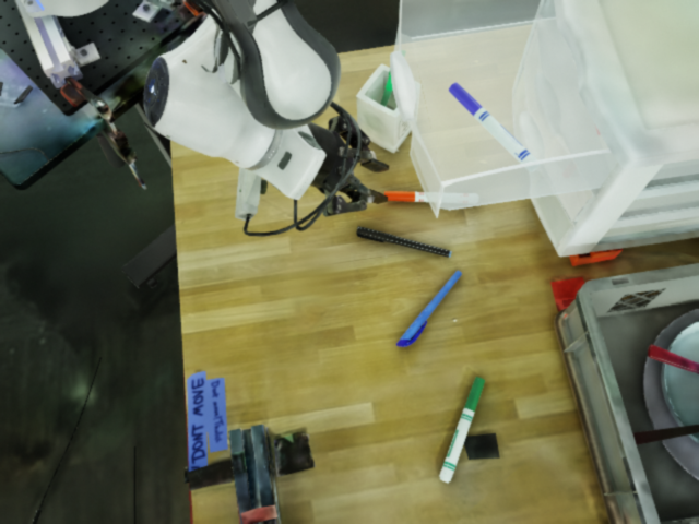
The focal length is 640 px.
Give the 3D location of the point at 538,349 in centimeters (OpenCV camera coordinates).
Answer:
(25.4, 11.8, 85.2)

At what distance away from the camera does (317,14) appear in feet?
6.65

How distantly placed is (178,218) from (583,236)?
565 millimetres

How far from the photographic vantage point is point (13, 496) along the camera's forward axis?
1.54 m

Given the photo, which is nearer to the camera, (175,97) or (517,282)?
(175,97)

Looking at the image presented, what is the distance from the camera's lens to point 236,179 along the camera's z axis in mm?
963

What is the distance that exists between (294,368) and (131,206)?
1135 millimetres

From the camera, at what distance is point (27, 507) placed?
1527 millimetres

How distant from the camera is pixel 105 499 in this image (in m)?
1.53

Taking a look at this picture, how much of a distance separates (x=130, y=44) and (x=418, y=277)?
60.9 centimetres

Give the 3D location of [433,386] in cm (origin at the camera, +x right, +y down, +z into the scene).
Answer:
(11.0, 16.5, 84.0)

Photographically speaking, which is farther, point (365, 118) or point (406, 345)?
point (365, 118)

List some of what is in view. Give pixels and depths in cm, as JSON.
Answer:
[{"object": "white marker", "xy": [460, 432], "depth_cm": 80.4}, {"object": "red strip", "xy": [673, 357], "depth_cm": 79.8}, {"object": "black pen", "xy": [421, 247], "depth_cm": 90.0}]

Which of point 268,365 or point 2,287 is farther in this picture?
point 2,287

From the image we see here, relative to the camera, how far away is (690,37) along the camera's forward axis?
661mm

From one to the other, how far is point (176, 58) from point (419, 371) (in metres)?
0.49

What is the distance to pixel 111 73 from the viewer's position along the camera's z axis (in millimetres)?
1020

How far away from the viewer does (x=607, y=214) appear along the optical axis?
723 millimetres
